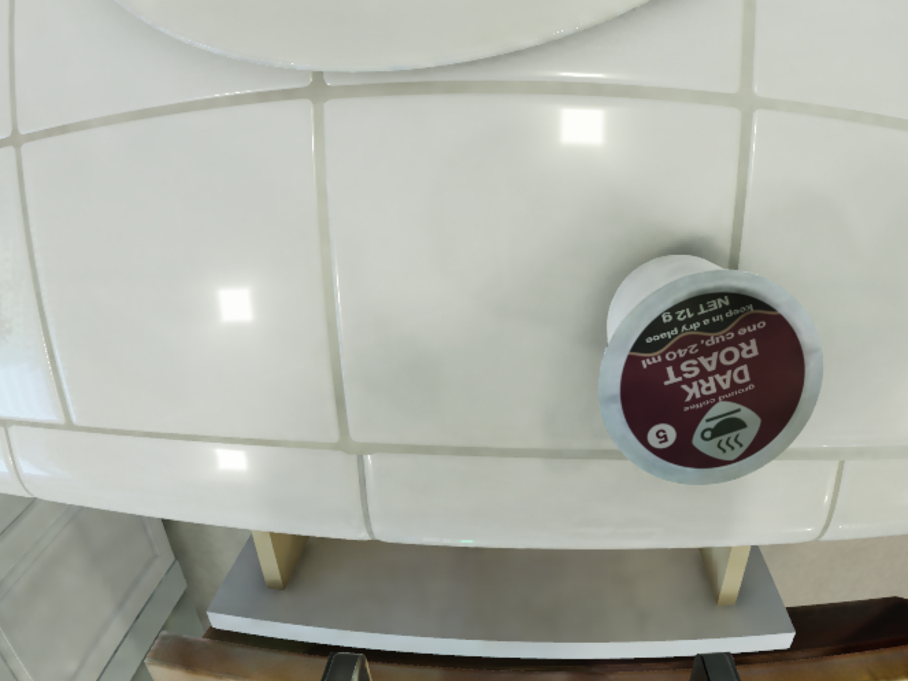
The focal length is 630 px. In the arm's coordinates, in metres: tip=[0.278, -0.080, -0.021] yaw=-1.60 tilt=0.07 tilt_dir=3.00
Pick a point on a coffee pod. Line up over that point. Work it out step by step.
Coffee pod: at (703, 363)
Where the gripper would land: (534, 505)
Offset right in the picture ≈ 0.035 m
Offset up in the picture ≈ 0.066 m
Picture right, in the arm's axes = (cos(yaw), sin(yaw)) = (cos(-1.60), sin(-1.60)) = (-0.029, -1.000)
Picture up, in the arm's axes = (-sin(yaw), cos(yaw)) = (1.000, -0.029)
Move = offset right * picture right + offset up * picture up = 0.035 * (-0.029, -1.000) + 0.066 * (1.000, -0.029) = (0.065, -0.037) m
Goal = tip + move = (0.278, -0.080) + (0.065, -0.037) = (0.343, -0.117) m
Length of the move = sqrt(0.065^2 + (-0.037)^2) = 0.075 m
Already lined up (within 0.02 m)? 0.075 >= 0.02, so no
